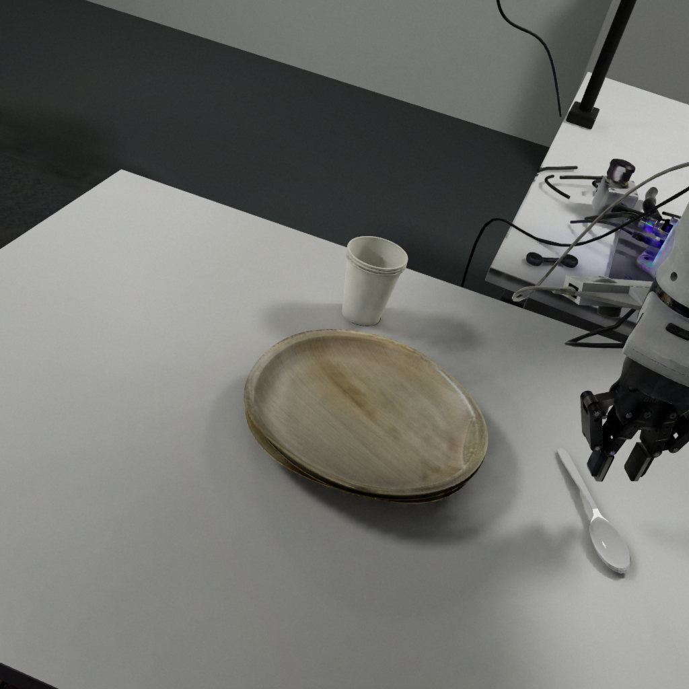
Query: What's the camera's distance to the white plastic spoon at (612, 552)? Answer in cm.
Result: 79.0
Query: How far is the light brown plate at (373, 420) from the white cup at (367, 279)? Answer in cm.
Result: 19.8
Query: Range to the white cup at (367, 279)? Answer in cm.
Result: 96.1
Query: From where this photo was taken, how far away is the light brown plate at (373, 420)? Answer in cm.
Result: 84.9
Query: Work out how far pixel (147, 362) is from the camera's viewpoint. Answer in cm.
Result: 87.7
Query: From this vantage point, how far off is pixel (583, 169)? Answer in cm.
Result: 153.4
